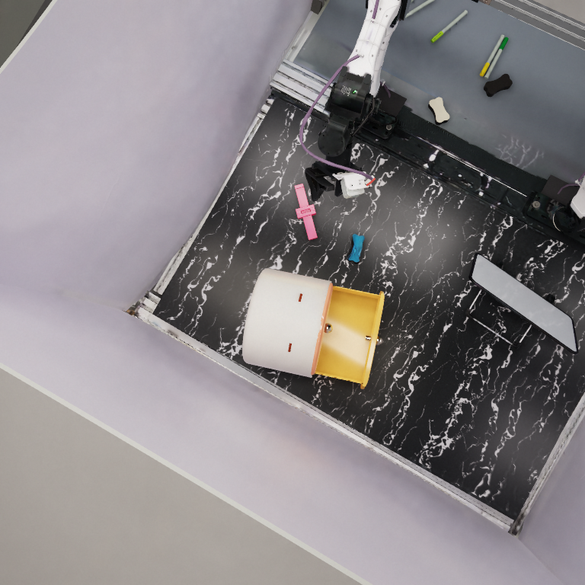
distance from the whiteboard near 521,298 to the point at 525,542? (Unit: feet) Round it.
roughly 2 feet
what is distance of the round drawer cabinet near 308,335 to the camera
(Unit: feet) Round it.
roughly 4 feet
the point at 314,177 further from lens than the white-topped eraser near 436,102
nope
